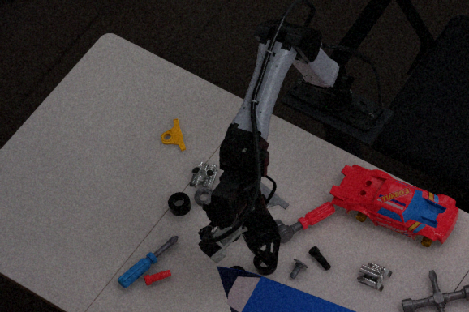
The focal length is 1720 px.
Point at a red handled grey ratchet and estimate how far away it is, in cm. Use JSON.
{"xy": [302, 224], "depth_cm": 341.9}
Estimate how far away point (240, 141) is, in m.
3.13
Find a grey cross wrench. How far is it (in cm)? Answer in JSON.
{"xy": [408, 305], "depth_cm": 329.2}
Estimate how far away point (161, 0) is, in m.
4.78
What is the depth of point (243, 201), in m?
3.14
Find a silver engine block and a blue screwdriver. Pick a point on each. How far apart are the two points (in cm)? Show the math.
Silver engine block: pixel (372, 275), depth ~ 334.6 cm
Blue screwdriver: pixel (152, 257), depth ~ 342.0 cm
Offset in the image plane ~ 43.8 cm
Depth offset = 342.0 - 334.6 = 7.4 cm
Total distance = sqrt(offset in the image plane**2 + depth offset**2) = sqrt(43.8**2 + 7.4**2) = 44.4 cm
